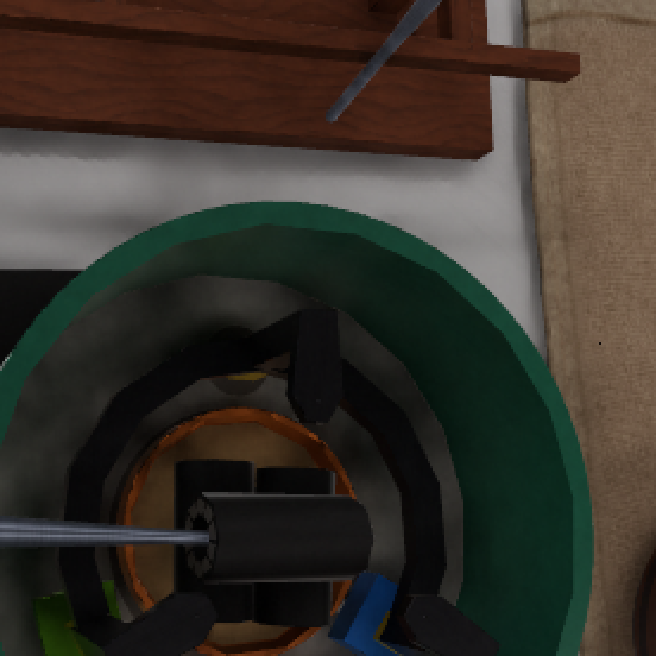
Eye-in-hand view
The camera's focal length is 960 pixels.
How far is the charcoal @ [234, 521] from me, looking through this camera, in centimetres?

approximately 23.9 centimetres

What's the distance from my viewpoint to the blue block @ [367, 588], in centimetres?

approximately 29.7 centimetres

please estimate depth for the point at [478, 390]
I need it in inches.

approximately 11.9 inches

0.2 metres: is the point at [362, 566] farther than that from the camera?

yes

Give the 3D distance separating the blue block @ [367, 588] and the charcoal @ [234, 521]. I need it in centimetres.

approximately 7.6 centimetres

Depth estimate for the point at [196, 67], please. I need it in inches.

approximately 14.2 inches

